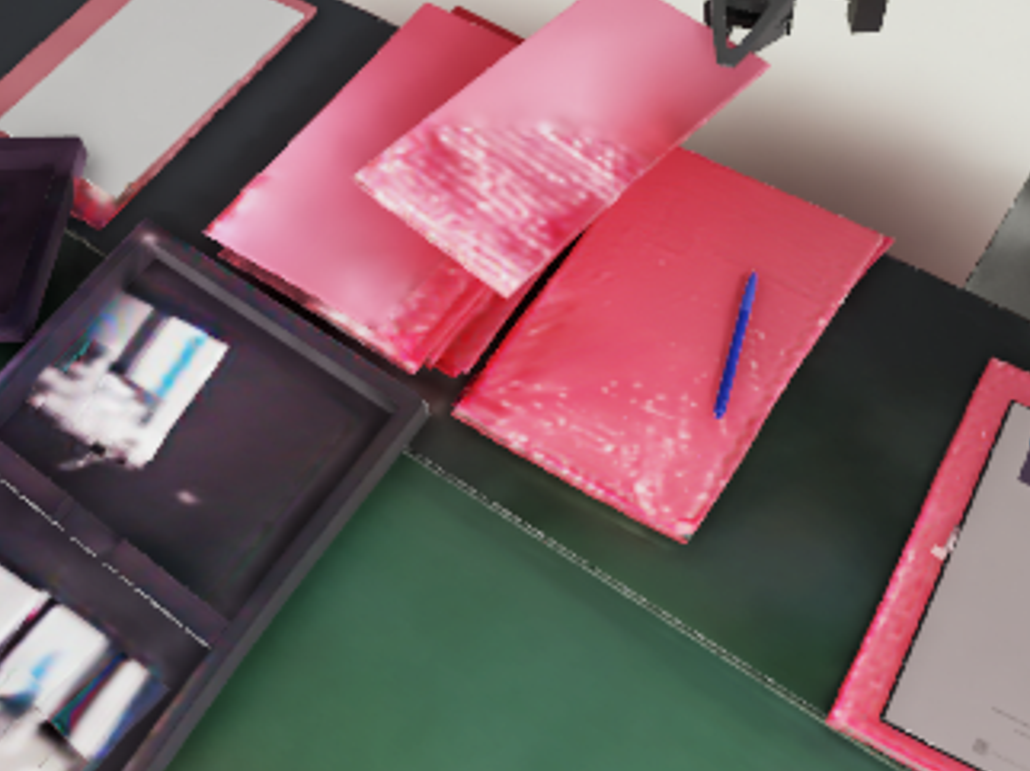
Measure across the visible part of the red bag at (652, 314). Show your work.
Actual span ≈ 19.4 cm
Edges: (566, 260), (779, 396)
Apparent span = √((779 - 566)² + (396 - 260)²) = 253 px
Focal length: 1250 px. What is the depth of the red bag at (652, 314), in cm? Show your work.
Depth = focal length · actual span / apparent span = 1250 · 19.4 / 253 = 95.8 cm
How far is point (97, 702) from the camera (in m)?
0.826
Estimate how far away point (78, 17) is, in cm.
117.5
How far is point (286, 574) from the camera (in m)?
0.837
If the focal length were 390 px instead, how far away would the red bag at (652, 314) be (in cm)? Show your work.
Depth = focal length · actual span / apparent span = 390 · 19.4 / 253 = 29.9 cm
